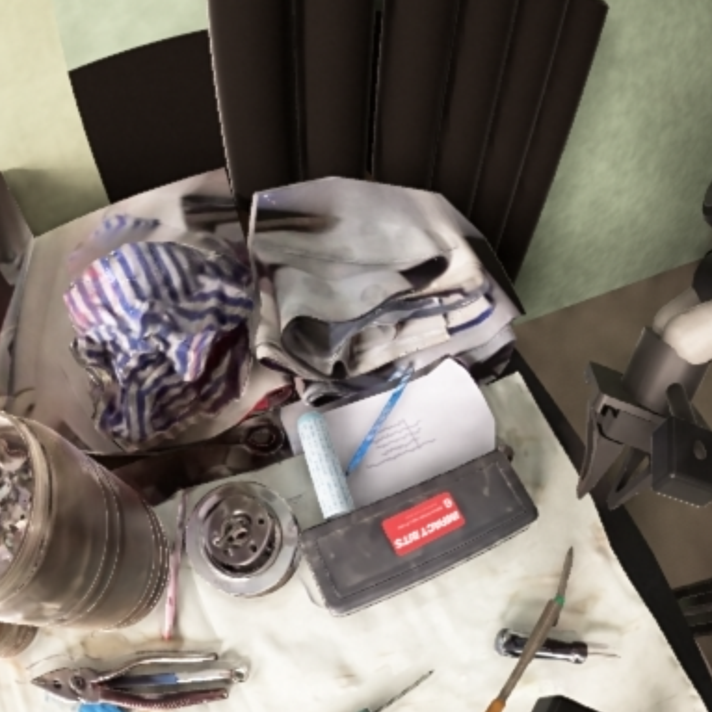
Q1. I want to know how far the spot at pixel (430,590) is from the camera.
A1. 13.3 in

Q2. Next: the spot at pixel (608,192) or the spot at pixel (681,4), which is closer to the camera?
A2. the spot at pixel (681,4)

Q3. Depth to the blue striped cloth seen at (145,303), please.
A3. 12.2 in

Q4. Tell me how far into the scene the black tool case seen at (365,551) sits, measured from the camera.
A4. 12.6 in

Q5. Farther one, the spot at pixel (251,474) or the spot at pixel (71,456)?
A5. the spot at pixel (251,474)

